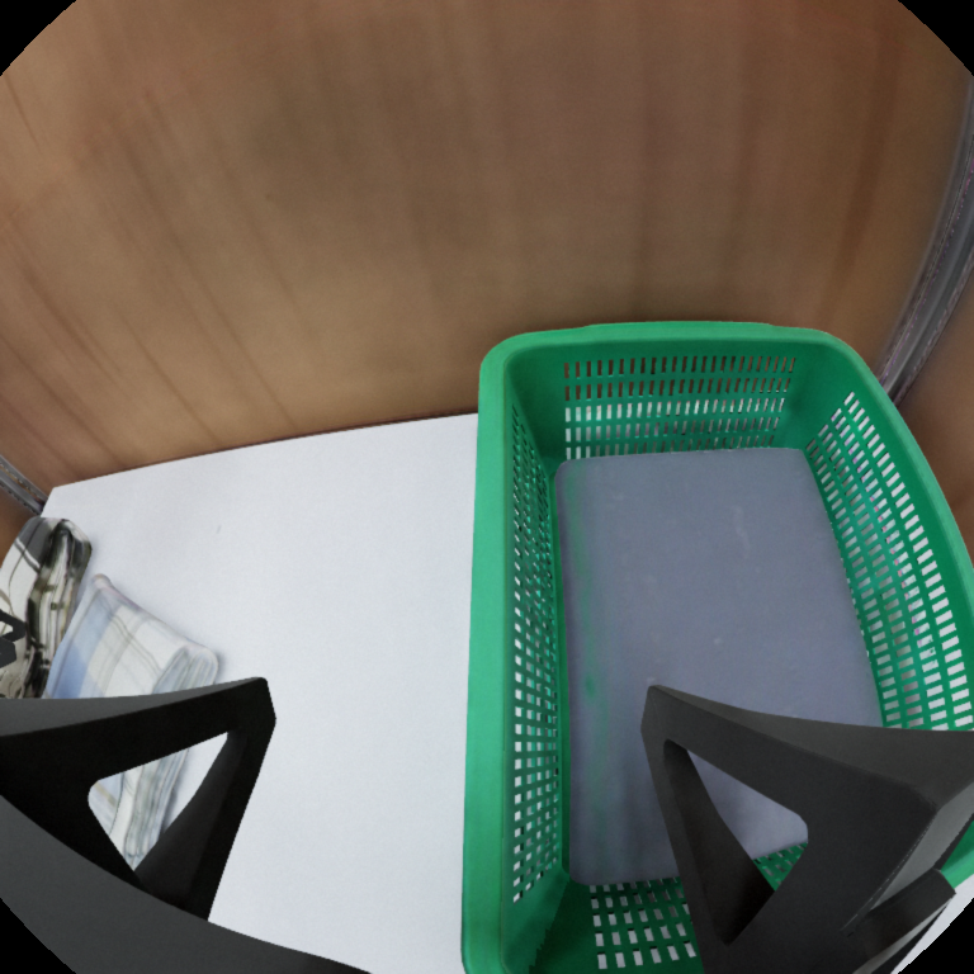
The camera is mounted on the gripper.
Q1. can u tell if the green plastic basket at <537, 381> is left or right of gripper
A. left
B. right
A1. B. right

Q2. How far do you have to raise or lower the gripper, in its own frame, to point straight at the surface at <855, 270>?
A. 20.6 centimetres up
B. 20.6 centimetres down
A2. A. 20.6 centimetres up

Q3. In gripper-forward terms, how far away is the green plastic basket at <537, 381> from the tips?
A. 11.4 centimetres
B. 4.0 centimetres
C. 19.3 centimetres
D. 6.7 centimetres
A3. C. 19.3 centimetres

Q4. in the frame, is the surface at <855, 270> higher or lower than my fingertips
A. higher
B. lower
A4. A. higher

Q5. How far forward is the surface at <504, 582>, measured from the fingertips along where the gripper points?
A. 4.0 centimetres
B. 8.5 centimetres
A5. B. 8.5 centimetres

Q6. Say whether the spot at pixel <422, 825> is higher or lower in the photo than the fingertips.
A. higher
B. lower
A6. B. lower

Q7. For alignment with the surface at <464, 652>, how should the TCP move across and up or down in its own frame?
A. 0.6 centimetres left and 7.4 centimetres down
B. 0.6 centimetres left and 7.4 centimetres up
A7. A. 0.6 centimetres left and 7.4 centimetres down

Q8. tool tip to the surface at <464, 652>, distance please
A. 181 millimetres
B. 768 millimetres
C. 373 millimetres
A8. A. 181 millimetres

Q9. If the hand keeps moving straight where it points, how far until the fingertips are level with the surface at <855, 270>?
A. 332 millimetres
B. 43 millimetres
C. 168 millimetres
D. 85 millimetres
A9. C. 168 millimetres

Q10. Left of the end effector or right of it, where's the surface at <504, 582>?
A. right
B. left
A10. A. right

